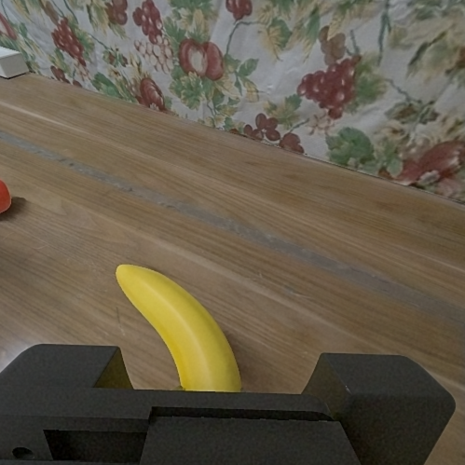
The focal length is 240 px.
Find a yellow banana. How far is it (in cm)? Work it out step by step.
Location: (184, 328)
Edge pixels: (162, 339), (207, 311)
Size in pixels = √((207 − 162)² + (339 − 311)²) = 53 px
Physical size ≈ 3.5 cm
Distance = focal length × physical size / size in pixels = 240 × 3.5 / 53 = 15.8 cm
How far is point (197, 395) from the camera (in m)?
0.039
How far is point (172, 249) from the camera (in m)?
0.342
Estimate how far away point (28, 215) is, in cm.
36.9
